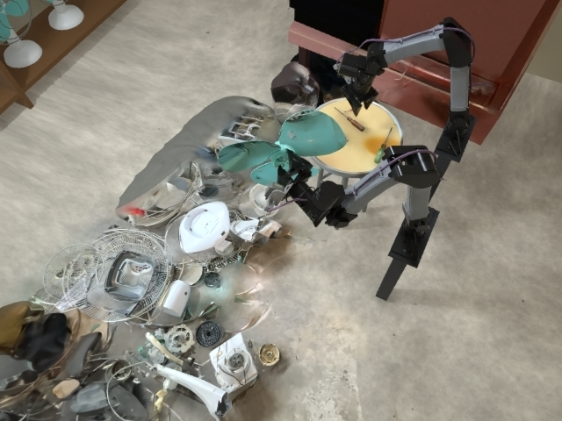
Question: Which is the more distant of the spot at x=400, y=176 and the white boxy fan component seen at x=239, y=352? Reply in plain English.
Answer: Between the white boxy fan component seen at x=239, y=352 and the spot at x=400, y=176, the one that lies farther from the camera is the white boxy fan component seen at x=239, y=352.

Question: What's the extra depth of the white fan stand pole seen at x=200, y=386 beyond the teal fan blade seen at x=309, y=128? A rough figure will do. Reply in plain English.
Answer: The white fan stand pole seen at x=200, y=386 sits deeper in the scene than the teal fan blade seen at x=309, y=128, by 44 cm.

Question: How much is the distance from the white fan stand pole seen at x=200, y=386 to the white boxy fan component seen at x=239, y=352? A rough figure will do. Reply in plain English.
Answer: The white boxy fan component seen at x=239, y=352 lies at a distance from the white fan stand pole seen at x=200, y=386 of about 19 cm.

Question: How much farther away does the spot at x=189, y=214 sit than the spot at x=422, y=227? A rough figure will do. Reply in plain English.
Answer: The depth of the spot at x=189, y=214 minus the depth of the spot at x=422, y=227 comes out to 74 cm.

